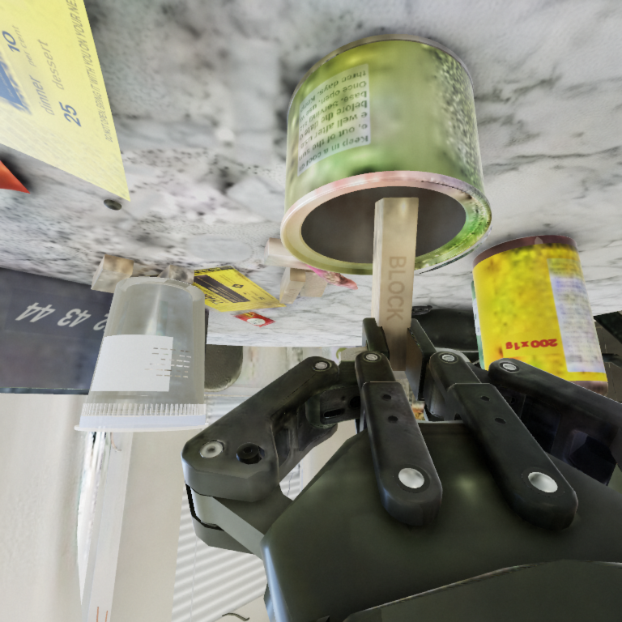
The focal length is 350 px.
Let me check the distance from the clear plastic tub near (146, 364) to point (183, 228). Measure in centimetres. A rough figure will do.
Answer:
roughly 12 centimetres
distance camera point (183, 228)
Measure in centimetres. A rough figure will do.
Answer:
roughly 27 centimetres
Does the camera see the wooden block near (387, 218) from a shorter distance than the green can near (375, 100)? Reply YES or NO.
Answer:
NO
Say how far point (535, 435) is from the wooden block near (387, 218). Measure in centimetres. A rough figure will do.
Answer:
roughly 9 centimetres
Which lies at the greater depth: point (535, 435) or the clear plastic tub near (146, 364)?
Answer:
the clear plastic tub near (146, 364)
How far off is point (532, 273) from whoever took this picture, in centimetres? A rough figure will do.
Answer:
roughly 27 centimetres
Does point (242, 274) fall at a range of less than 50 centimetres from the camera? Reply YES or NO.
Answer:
YES
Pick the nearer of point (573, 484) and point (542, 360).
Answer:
point (573, 484)
